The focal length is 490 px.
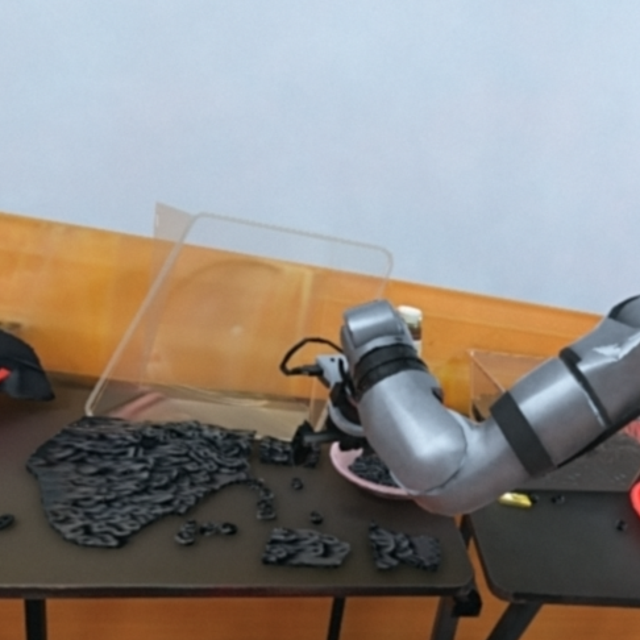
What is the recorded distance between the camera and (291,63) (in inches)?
34.16

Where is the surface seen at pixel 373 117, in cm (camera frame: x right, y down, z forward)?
(11.4, -33.5, 87.1)

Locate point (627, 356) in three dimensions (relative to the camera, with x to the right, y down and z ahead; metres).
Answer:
(0.199, 0.024, 0.273)

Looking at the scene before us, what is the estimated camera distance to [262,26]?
861 millimetres

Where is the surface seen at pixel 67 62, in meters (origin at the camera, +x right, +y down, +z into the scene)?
(-0.334, -0.372, 0.906)

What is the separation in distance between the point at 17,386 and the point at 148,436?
0.214 m

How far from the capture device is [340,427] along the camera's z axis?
1.711 feet

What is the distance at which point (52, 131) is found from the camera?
3.054 ft

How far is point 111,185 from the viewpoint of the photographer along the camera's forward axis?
0.941 m

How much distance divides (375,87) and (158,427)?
2.062ft

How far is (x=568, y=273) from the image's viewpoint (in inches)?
35.03

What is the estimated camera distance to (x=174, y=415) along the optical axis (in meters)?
0.870

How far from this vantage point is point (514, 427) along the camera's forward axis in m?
0.299

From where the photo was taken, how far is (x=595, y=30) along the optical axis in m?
0.796
